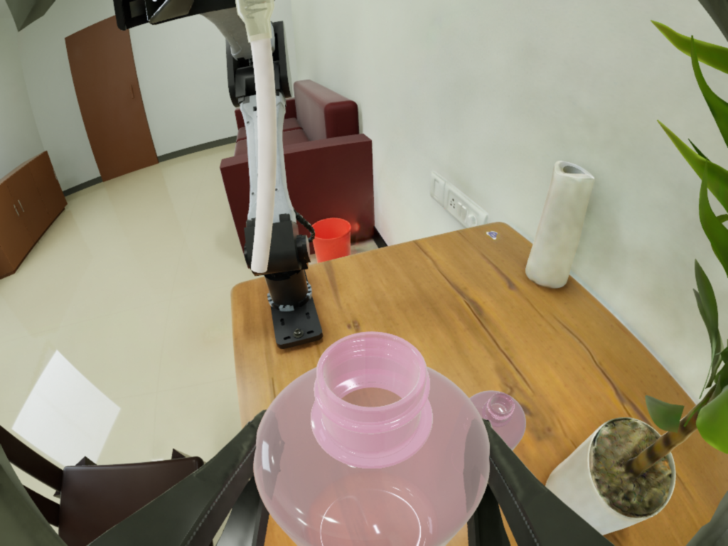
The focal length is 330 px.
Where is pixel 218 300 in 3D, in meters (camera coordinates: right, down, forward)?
(-0.742, 0.140, 1.589)

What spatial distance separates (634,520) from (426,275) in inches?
19.14

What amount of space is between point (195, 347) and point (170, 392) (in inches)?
9.92

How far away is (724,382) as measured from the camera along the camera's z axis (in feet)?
0.341

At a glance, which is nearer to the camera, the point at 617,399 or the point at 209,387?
the point at 617,399

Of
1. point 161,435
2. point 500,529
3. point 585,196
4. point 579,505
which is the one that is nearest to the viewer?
point 500,529

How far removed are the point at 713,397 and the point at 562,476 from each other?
18.1cm

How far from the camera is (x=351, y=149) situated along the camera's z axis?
5.094 feet

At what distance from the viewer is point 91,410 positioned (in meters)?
1.045

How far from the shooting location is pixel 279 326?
483 millimetres

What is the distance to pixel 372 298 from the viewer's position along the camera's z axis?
1.788 feet

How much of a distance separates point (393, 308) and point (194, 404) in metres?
1.039

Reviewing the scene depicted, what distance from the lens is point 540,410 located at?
1.170 feet

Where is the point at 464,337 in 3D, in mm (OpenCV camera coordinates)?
(147, 94, 466)

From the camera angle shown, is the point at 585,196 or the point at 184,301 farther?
the point at 184,301

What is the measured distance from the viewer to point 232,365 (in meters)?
1.277

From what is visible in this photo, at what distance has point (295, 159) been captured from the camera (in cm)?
149.8

